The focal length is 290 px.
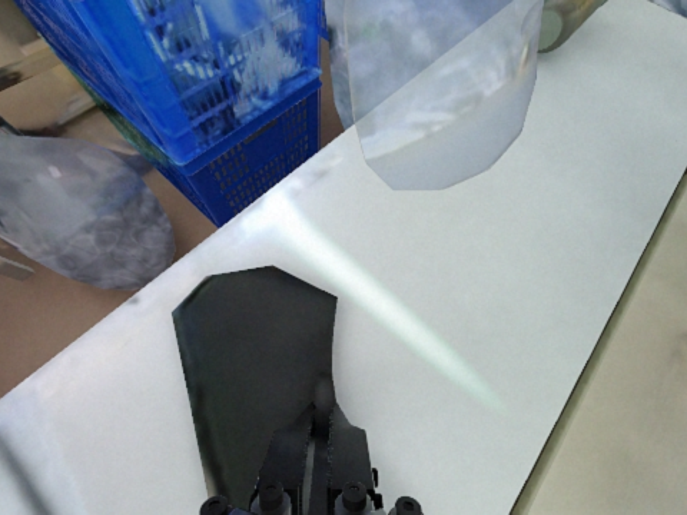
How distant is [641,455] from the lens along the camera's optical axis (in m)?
0.152

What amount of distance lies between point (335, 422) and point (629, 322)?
0.189 m

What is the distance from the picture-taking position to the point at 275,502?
7.0cm

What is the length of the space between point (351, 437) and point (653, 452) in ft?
0.552

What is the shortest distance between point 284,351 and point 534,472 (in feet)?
0.464

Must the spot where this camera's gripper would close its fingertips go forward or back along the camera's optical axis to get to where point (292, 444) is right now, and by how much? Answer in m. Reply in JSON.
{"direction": "back", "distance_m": 0.045}

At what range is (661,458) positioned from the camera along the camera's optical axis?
152 mm

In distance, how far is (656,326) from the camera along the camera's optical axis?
180mm

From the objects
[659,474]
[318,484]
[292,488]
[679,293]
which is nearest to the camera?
[292,488]

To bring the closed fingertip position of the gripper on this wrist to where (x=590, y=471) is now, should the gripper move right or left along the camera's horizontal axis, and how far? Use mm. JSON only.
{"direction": "right", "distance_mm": 132}

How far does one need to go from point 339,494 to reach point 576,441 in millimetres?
143

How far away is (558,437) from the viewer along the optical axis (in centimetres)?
15.3

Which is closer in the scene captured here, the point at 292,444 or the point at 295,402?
the point at 292,444

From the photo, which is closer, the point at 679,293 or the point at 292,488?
the point at 292,488

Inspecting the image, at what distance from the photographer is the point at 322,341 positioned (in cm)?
15.2

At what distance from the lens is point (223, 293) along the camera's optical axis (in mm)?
158

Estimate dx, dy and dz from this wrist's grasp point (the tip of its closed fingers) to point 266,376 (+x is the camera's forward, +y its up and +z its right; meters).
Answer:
(0.003, 0.011, -0.030)

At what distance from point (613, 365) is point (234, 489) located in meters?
0.210

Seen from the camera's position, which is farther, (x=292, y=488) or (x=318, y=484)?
(x=318, y=484)

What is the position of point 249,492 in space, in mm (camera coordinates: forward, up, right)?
(126, -104, -43)

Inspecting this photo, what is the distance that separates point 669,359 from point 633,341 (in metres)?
0.021

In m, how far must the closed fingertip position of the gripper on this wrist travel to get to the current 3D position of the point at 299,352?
0.027

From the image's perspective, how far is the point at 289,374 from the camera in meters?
0.145

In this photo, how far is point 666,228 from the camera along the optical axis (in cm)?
21.0

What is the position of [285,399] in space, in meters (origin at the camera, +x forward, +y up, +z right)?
(0.140, -0.070, -0.030)

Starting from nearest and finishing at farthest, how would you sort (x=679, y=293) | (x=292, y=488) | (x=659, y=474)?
(x=292, y=488) → (x=659, y=474) → (x=679, y=293)

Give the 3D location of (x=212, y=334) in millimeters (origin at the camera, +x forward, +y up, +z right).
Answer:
(150, -40, -71)
